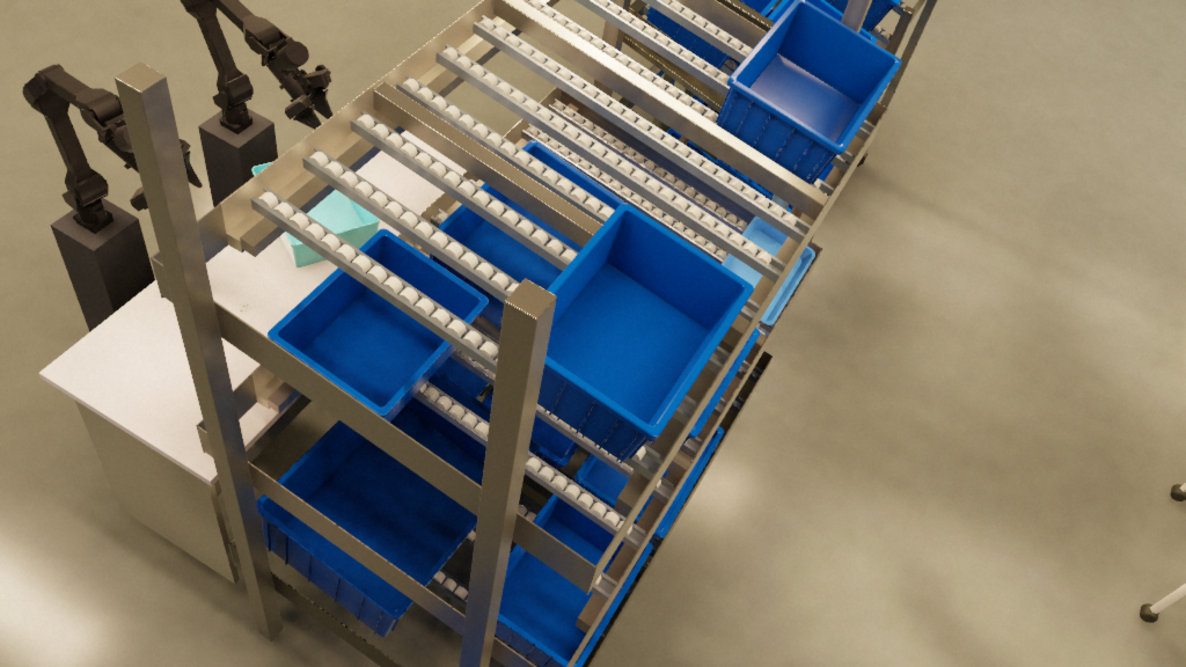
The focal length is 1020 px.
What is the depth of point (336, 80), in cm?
405.4
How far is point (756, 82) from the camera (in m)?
2.407
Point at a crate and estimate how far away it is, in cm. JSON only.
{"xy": [638, 316], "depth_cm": 191.8}
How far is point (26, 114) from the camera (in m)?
3.680
